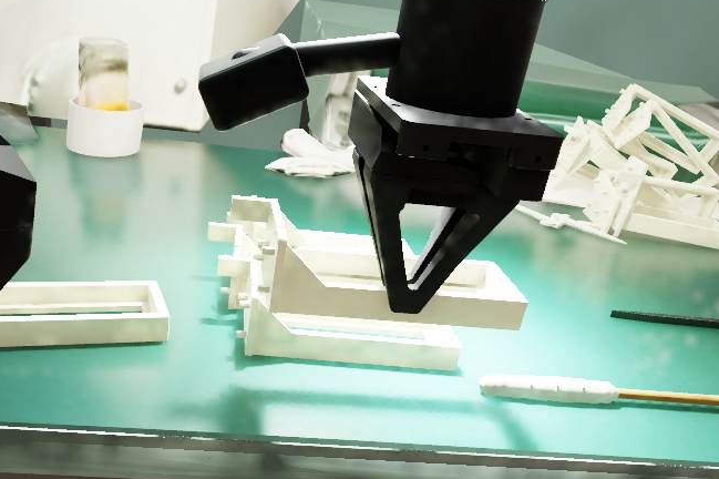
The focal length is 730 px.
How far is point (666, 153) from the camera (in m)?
0.847
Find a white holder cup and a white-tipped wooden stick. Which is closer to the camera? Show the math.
White holder cup: at (80, 139), depth ≈ 78.3 cm
White-tipped wooden stick: at (520, 383), depth ≈ 42.3 cm
Compare the depths: 42.3 < 78.3
Closer to the camera: white-tipped wooden stick
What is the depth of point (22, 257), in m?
0.145
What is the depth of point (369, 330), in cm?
48.0
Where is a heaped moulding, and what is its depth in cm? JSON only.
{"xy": [635, 125], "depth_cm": 79.7}
